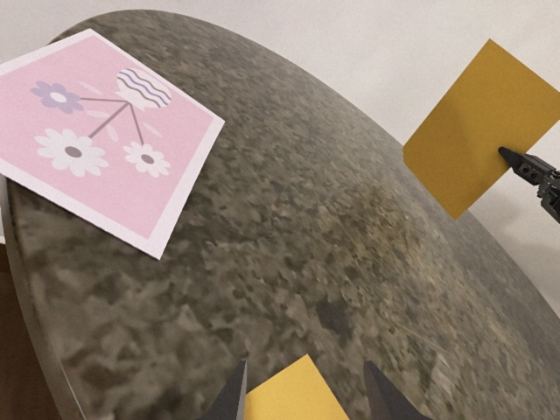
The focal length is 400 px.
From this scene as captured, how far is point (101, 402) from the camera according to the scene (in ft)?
0.476

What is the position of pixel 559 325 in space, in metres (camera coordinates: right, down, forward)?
(0.428, 0.178, 0.607)

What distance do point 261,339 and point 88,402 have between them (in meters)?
0.092

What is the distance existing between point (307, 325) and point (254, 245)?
0.062m

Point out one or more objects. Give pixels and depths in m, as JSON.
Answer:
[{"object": "pink flower card", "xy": [119, 142], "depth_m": 0.246}]

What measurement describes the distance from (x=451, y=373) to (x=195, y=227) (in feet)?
0.765

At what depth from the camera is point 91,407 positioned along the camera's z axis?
14.2 cm

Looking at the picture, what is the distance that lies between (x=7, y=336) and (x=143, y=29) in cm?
75.7

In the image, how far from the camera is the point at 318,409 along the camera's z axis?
0.202 m

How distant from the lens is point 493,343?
1.325 ft

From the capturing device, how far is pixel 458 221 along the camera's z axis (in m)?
0.656

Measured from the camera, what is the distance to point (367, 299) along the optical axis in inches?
12.16

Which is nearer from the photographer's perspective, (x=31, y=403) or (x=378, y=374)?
(x=378, y=374)

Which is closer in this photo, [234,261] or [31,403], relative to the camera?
[234,261]

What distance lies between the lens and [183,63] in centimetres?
39.5

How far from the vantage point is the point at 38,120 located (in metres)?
0.216

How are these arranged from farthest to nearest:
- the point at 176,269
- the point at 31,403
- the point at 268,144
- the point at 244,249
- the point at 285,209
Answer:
the point at 31,403 → the point at 268,144 → the point at 285,209 → the point at 244,249 → the point at 176,269

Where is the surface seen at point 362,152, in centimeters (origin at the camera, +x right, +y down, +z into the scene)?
(12.0, -8.3, 57.8)
